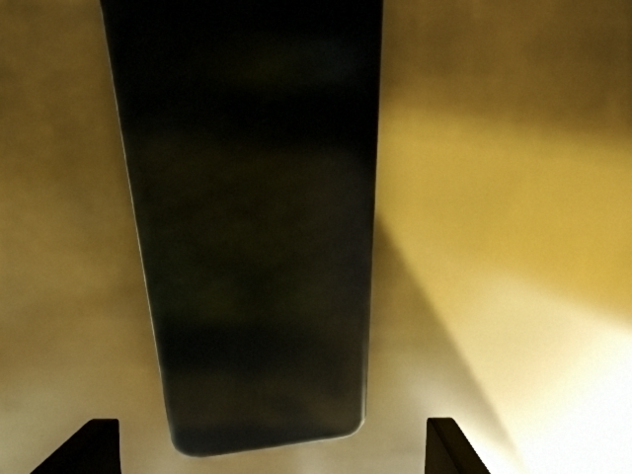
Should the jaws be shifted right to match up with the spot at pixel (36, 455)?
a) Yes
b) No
b
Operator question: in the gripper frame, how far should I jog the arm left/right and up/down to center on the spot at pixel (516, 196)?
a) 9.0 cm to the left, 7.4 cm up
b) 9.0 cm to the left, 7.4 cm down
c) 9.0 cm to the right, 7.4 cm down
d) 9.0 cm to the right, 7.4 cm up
d
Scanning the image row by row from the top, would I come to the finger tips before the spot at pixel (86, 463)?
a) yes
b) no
a
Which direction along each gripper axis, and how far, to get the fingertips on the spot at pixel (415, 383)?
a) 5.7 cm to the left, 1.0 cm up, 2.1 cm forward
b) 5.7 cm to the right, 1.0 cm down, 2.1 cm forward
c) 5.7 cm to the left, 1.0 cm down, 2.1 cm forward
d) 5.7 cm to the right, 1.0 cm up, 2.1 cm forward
b
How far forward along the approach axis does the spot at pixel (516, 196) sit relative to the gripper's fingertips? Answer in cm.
1.5 cm
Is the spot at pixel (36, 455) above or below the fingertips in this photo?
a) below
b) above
a
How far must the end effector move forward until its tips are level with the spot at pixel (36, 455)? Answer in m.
0.007 m
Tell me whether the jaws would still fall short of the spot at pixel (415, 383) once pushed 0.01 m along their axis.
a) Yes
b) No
a
